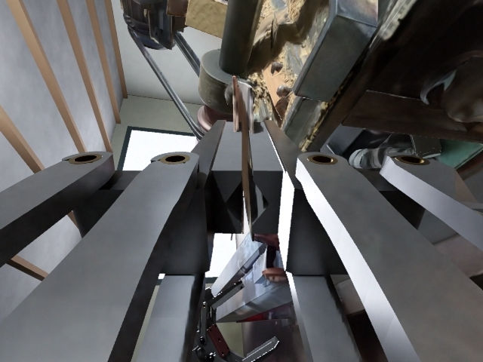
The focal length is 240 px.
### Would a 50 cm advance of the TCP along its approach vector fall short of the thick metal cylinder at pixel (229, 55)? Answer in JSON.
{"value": false}

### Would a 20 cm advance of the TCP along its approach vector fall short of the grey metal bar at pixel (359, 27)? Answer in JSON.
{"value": false}

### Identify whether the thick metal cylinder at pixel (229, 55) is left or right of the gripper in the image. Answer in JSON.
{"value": "left"}

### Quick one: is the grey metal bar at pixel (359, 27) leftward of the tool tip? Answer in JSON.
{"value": false}

